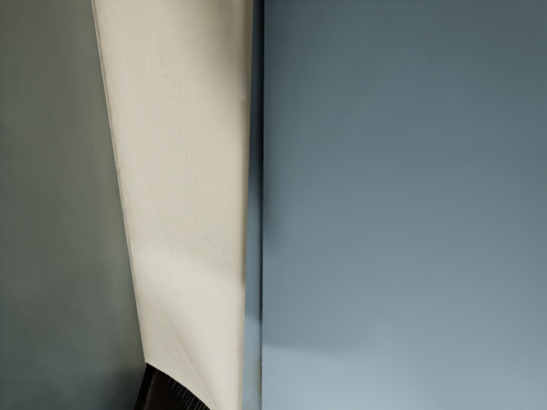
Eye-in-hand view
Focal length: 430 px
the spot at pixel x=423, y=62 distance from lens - 77 mm
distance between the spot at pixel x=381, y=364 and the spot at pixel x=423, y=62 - 71 mm
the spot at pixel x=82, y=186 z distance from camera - 105 mm
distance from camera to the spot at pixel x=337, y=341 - 106 mm
